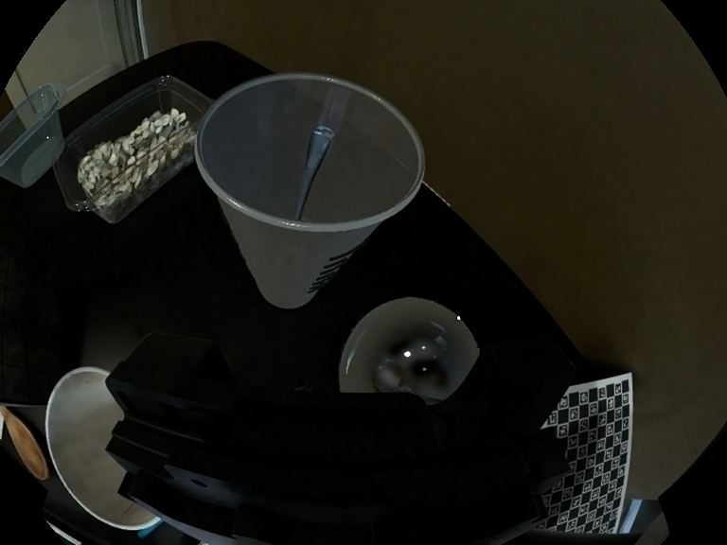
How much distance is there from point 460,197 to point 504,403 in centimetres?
33.3

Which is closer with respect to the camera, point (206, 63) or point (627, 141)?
point (627, 141)

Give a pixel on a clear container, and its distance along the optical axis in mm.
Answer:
(131, 187), 200 mm

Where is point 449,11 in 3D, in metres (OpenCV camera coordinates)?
(0.084, -0.257, 0.179)

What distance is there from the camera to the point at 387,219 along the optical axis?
1.035 ft

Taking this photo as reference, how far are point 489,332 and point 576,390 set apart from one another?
16.4cm

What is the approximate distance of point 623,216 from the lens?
19.4 cm

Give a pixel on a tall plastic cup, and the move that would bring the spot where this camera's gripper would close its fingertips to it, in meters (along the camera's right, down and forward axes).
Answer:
(383,149), offset (0.018, -0.136, -0.011)

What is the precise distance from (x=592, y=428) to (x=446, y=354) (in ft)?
0.905

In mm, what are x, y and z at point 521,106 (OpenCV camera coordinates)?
(155, -163, 208)

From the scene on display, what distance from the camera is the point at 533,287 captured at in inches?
13.42

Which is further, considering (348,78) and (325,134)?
(348,78)

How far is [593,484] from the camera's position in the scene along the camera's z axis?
211 mm

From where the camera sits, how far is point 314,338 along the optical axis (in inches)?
9.51

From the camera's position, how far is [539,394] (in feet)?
0.146

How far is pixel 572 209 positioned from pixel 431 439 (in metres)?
0.312

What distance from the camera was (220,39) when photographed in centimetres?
39.1

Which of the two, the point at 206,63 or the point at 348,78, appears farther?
the point at 206,63

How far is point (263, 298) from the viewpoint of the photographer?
241 millimetres
